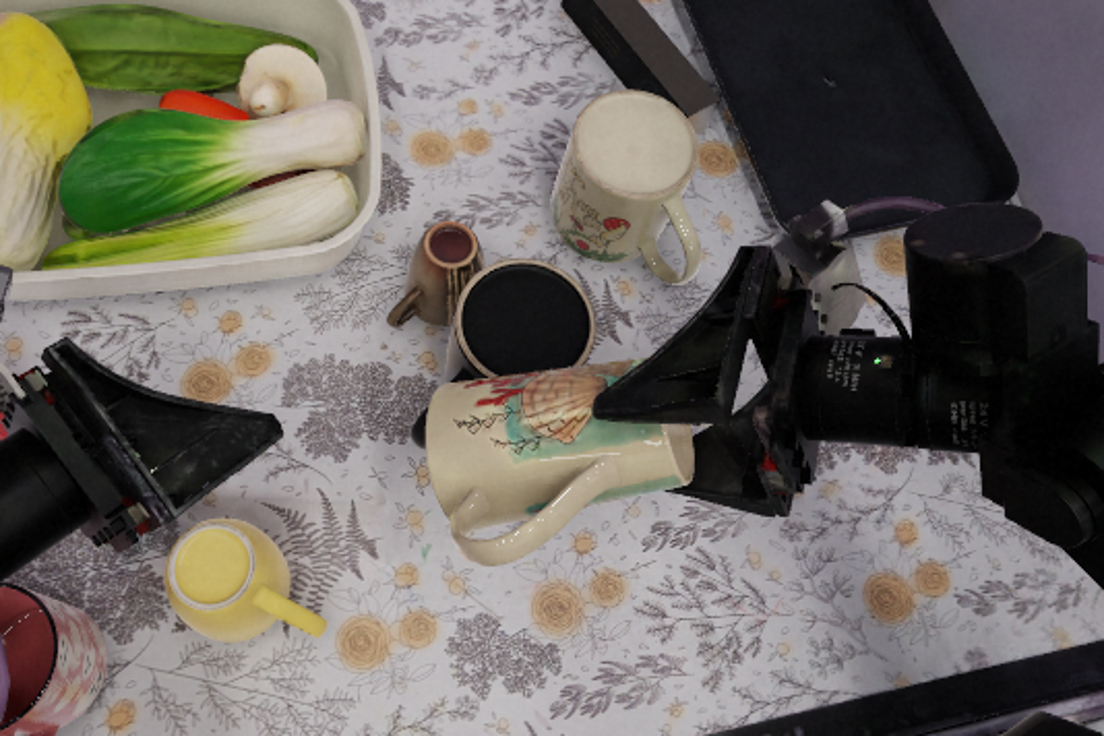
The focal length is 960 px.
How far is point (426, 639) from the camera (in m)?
0.71
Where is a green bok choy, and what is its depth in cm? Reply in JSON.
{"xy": [133, 158], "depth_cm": 73.2}
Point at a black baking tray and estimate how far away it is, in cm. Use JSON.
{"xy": [854, 100], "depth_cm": 92.1}
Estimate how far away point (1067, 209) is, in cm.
90.1
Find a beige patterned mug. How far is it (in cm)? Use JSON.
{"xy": [528, 428], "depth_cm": 53.9}
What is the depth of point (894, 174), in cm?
89.2
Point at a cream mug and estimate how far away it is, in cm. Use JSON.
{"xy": [627, 189], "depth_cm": 74.1}
